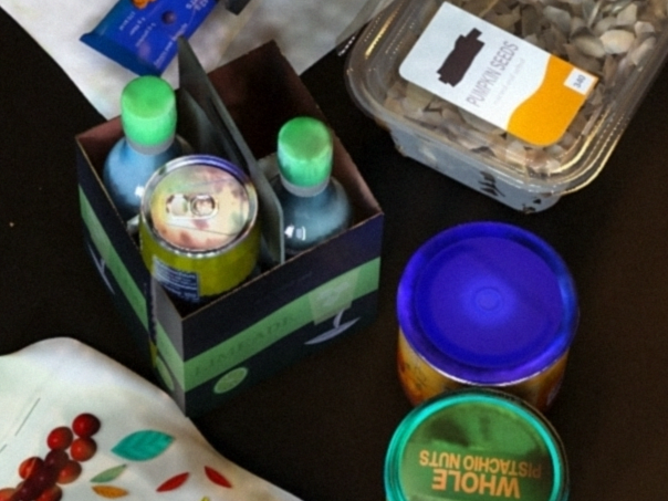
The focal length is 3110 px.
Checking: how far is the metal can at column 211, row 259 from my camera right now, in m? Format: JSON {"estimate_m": 1.42}
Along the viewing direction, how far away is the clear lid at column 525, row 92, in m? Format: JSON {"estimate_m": 1.56}
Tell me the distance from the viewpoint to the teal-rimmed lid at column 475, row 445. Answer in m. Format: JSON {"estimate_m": 1.47}
